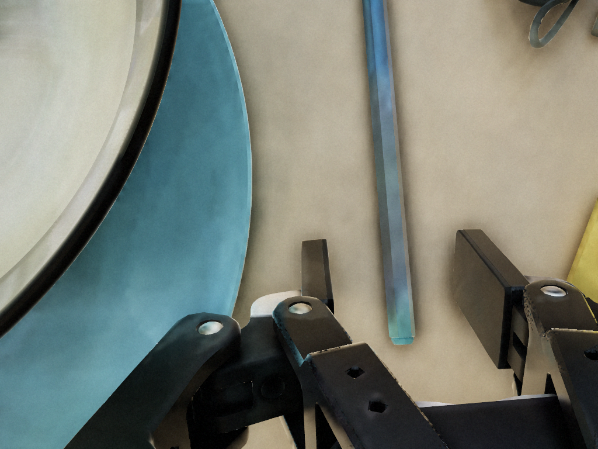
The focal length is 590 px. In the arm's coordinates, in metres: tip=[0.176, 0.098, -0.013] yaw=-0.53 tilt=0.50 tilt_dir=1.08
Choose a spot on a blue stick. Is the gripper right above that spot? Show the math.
Blue stick: at (381, 99)
Going straight down, the gripper lands at: (381, 267)
Offset right in the picture ≈ 0.002 m
Offset up in the picture ≈ 0.051 m
Picture right, in the arm's axes = (cos(yaw), sin(yaw)) = (cos(-0.53), sin(-0.53)) = (0.863, -0.506)
Picture up, in the arm's axes = (-sin(yaw), cos(yaw)) = (0.506, 0.863)
Move = offset right × picture right + offset up × picture up = 0.002 × (0.863, -0.506) + 0.051 × (0.506, 0.863) = (0.028, 0.043) m
New position = tip + move = (0.176, 0.098) + (0.028, 0.043) = (0.204, 0.141) m
Length of the move = √(0.028² + 0.043²) = 0.051 m
Lined up (within 0.02 m)? 0.051 ≥ 0.02, so no
